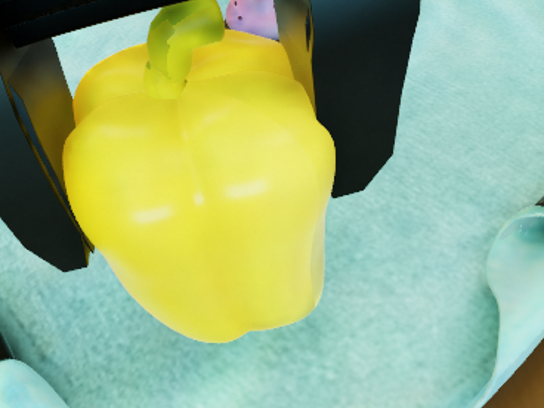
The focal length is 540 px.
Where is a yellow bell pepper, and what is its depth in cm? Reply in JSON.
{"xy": [223, 221], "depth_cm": 7.5}
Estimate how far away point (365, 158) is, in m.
0.086
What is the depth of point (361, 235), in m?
0.158
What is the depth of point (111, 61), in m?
0.088
